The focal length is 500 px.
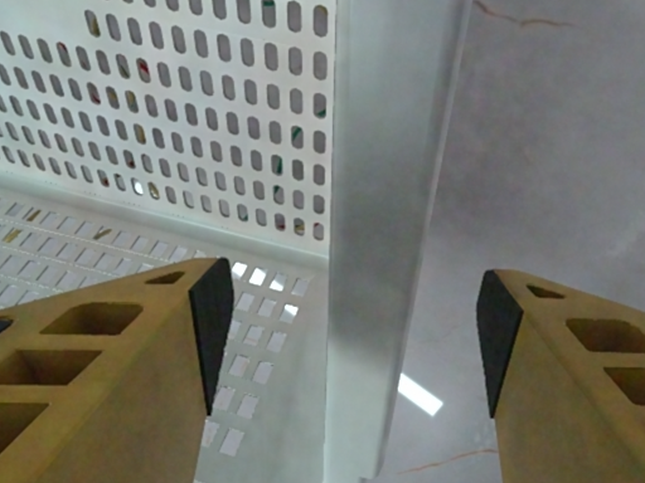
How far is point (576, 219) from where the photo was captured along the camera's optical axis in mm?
250

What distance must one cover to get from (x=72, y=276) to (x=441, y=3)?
37.0 cm

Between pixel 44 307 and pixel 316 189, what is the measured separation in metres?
0.144

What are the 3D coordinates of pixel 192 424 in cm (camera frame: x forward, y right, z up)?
(8.8, -2.1, -3.0)

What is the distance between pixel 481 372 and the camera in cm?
29.3

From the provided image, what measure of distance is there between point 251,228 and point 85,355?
0.582ft

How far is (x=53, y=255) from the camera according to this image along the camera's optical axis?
25.4 cm

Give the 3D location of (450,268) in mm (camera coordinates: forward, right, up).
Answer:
(280, 75, -15)

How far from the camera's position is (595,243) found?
251 mm

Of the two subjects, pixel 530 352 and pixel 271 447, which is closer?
pixel 530 352

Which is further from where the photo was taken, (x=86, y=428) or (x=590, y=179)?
(x=590, y=179)

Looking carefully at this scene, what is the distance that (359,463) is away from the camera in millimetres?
134

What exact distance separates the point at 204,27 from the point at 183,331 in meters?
0.140

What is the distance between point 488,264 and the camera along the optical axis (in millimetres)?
273

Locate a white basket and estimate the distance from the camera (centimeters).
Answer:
(299,458), 18.8 centimeters

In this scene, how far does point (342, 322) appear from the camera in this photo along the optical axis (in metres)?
0.099

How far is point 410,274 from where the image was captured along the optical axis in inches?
3.33

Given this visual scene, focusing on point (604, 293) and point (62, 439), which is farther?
point (604, 293)
